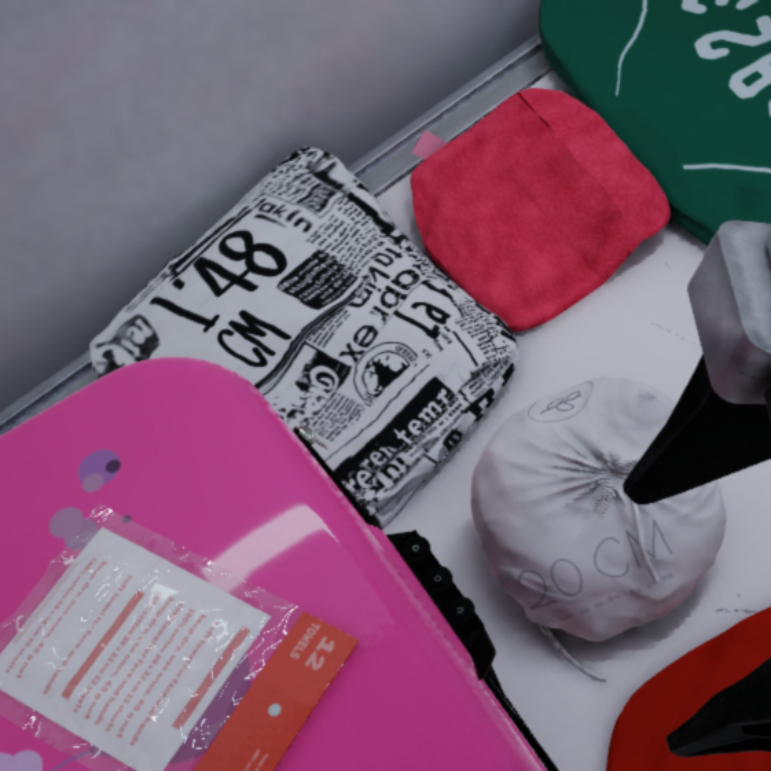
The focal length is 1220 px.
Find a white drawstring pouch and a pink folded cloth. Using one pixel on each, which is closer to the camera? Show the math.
White drawstring pouch: pixel (555, 527), depth ≈ 73.2 cm
Pink folded cloth: pixel (505, 235), depth ≈ 94.0 cm
Depths: 73.2 < 94.0
Closer: white drawstring pouch
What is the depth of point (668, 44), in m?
1.022
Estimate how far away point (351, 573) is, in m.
0.575
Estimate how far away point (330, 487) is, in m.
0.617
